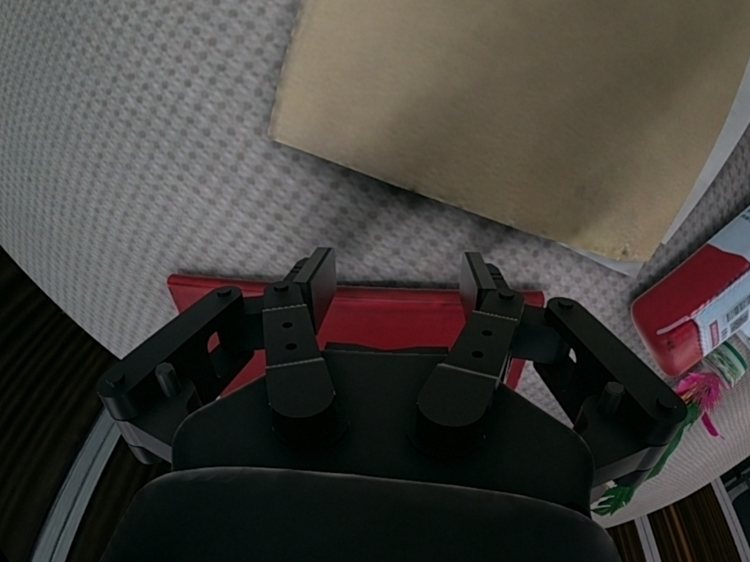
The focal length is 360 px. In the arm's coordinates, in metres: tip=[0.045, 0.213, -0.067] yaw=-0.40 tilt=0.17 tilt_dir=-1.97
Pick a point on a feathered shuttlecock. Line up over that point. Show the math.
Feathered shuttlecock: pixel (720, 369)
Spot straight below the gripper: (400, 245)
Offset right in the image ≈ 0.240 m
Offset up in the image ≈ -0.083 m
Image right, in the arm's axes = (cos(yaw), sin(yaw)) = (cos(-0.40), sin(-0.40)) = (0.921, -0.389)
Image up, in the arm's axes = (-sin(yaw), cos(yaw)) = (0.389, 0.921)
Move = offset right × image right + offset up × image up = 0.240 × (0.921, -0.389) + (-0.083) × (0.389, 0.921) = (0.189, -0.170) m
New position = tip + move = (0.045, 0.213) + (0.189, -0.170) = (0.234, 0.043) m
Distance to move = √(0.189² + (-0.170)²) = 0.254 m
Lined up before moving (within 0.02 m)? 0.254 ≥ 0.02, so no
